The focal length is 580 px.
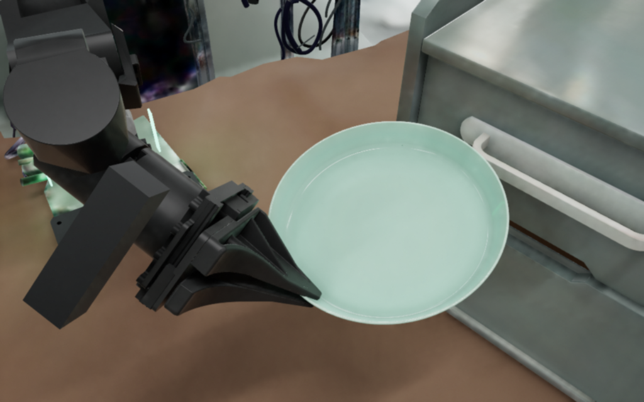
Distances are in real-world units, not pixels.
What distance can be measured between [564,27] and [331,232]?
28.8cm

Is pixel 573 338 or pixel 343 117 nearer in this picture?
pixel 573 338

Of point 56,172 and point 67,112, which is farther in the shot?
point 56,172

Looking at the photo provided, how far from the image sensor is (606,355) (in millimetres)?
560

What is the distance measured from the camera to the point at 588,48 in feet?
1.637

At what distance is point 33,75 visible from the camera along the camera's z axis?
0.300 m

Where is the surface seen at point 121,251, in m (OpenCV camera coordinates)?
(-0.106, 0.027, 0.303)

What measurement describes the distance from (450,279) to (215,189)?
18.3 cm

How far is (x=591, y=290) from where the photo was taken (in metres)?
0.531

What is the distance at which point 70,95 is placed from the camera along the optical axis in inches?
11.86

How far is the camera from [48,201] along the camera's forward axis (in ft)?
2.663

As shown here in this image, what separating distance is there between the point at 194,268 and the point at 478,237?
21.5cm

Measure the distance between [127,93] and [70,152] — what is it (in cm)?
10.4

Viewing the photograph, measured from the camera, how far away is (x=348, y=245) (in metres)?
0.455

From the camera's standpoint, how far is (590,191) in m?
0.480

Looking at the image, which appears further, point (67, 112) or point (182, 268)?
point (182, 268)

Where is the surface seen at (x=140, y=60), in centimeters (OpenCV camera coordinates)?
(-53.9, -41.8, 171.2)
